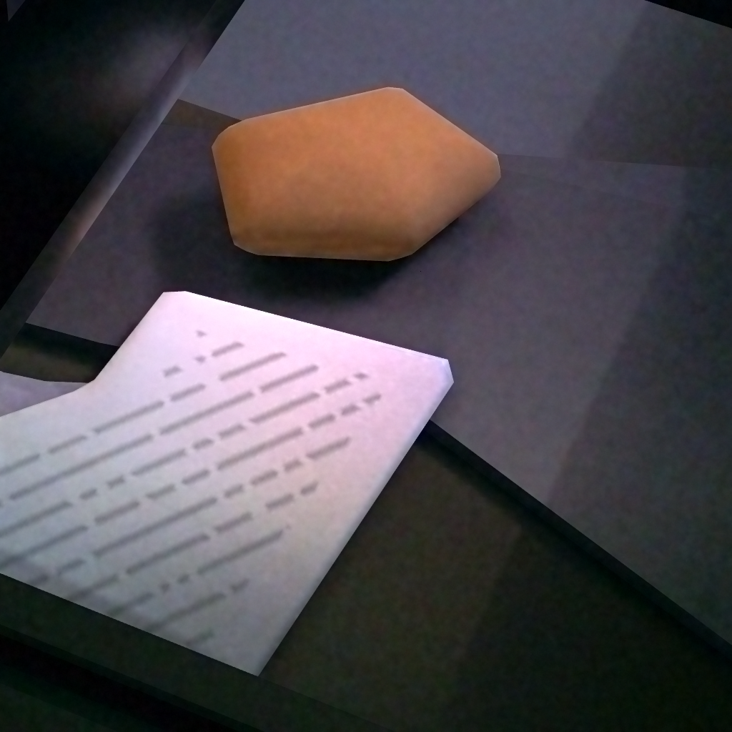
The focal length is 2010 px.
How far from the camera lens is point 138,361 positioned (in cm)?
42.4

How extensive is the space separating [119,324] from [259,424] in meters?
0.05

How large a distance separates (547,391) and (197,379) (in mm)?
77

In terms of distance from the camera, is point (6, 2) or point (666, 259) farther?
point (666, 259)

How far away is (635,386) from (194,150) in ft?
0.39

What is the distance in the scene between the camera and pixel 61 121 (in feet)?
0.86

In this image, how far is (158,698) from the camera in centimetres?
22.1

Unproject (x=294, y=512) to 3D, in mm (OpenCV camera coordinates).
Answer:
(-14, 30, 406)

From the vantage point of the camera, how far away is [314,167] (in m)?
0.44

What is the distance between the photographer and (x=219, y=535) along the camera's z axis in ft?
1.31

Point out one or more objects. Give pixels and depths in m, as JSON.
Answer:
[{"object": "orange block", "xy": [363, 149], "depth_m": 0.442}]

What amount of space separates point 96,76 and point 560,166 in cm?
23.7

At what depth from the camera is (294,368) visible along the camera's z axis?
1.404ft

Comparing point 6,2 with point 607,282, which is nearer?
point 6,2

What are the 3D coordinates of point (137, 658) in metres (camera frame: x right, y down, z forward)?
(-0.025, 0.032, 0.223)

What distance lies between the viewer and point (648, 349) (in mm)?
450

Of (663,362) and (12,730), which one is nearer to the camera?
(12,730)

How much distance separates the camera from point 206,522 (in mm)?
401
